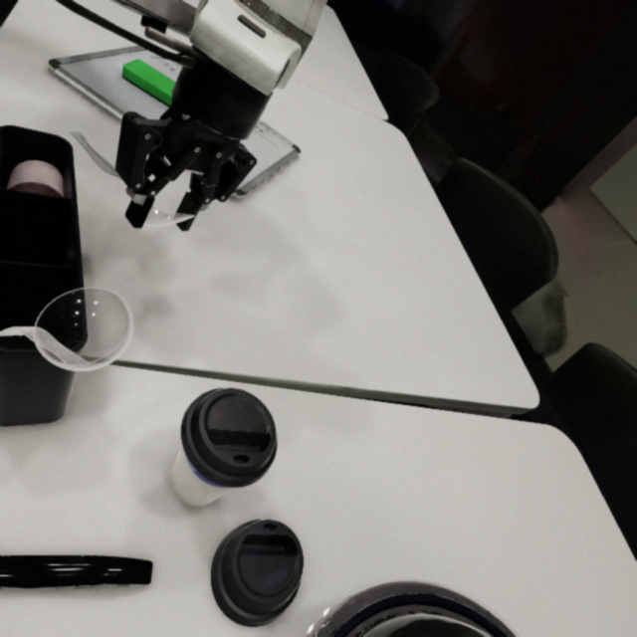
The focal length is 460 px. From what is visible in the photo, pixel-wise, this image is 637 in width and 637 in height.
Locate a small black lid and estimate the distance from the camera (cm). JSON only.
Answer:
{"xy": [251, 580], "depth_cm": 37.5}

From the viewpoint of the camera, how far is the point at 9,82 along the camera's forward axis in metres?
0.648

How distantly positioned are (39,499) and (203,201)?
0.987 feet

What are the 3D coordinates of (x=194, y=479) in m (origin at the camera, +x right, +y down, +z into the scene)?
(-0.100, 0.129, 0.370)

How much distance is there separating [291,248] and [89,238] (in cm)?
28.8

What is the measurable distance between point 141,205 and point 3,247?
13.3 cm

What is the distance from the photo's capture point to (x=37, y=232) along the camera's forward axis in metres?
0.433

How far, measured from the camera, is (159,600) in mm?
355

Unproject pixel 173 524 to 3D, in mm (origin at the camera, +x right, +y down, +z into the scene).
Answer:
(-124, 176, 394)

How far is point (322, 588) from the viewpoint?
1.375 feet

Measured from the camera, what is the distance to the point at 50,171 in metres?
0.440

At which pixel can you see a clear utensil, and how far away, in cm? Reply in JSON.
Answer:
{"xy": [84, 142], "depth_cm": 52.5}

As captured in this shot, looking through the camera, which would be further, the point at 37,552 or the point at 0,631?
the point at 37,552

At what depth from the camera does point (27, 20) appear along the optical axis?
0.766 metres

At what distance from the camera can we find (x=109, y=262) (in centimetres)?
53.5

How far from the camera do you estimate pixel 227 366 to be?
522 mm

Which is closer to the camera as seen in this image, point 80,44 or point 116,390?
point 116,390

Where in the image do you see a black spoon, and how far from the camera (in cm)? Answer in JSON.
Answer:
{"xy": [68, 576], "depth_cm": 33.2}

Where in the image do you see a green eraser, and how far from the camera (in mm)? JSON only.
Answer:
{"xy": [141, 71], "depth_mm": 784}

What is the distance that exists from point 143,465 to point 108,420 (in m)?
0.053

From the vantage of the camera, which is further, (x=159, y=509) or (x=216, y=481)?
(x=159, y=509)
